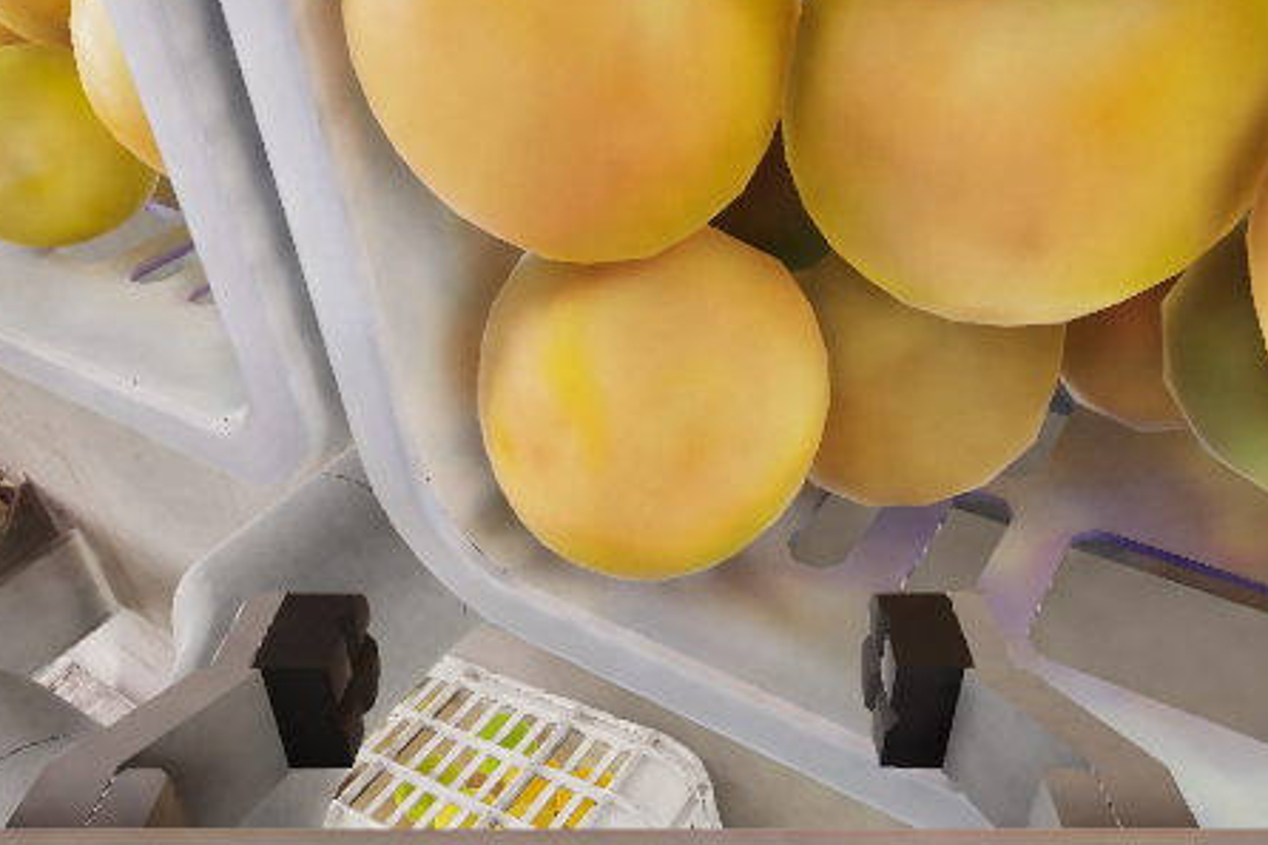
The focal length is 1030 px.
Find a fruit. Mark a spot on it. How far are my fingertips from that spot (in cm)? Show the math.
Where the fingertips would meet: pixel (619, 623), depth: about 14.4 cm
Fruit: pixel (649, 374), depth: about 15.6 cm
Ahead = object depth - fingertip depth = 15.6 - 14.4 = 1.2 cm
Right of the fingertips: about 0.4 cm
Down from the fingertips: about -3.7 cm
Distance = sqrt(ahead^2 + right^2 + down^2) = sqrt(1.2^2 + 0.4^2 + (-3.7)^2) = 3.9 cm
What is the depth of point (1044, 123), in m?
0.11
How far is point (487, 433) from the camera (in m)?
0.18
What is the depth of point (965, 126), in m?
0.12
